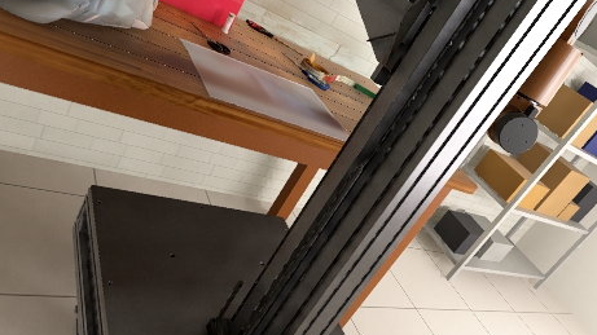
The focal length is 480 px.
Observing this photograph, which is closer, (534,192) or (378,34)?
(378,34)

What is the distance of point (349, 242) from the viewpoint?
0.751 m

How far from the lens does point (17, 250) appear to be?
1.402 metres

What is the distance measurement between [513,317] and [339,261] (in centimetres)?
230.5

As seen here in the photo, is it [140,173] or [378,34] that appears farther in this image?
[140,173]

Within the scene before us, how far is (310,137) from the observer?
1076 mm

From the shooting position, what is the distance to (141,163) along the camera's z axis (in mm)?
1935

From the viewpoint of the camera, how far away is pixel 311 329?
31.93 inches

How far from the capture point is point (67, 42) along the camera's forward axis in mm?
826

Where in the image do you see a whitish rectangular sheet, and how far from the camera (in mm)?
[253,88], 1104 mm

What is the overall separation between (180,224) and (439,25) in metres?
0.785

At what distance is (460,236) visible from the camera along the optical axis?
8.614ft

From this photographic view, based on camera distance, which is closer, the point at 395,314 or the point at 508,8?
the point at 508,8

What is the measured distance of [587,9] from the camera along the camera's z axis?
1.032 m

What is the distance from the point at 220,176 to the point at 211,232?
921 mm

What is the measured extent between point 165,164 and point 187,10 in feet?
2.594

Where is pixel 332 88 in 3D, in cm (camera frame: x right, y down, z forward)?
(10.7, -24.5, 149.6)

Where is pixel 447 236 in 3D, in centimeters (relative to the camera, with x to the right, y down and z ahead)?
(85.9, 39.6, 269.6)
